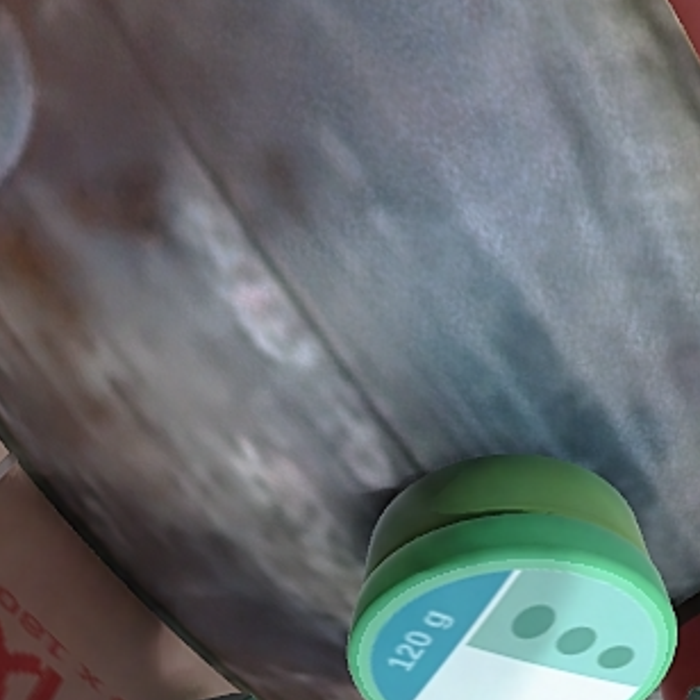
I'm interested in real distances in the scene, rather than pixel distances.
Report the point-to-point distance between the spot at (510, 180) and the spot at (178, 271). 0.093m
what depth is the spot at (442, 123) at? 0.156m
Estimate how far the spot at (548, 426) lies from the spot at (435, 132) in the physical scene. 0.088m
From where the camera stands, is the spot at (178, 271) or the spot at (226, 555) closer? The spot at (178, 271)
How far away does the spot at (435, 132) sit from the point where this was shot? 0.157m
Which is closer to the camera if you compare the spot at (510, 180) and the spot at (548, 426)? The spot at (510, 180)
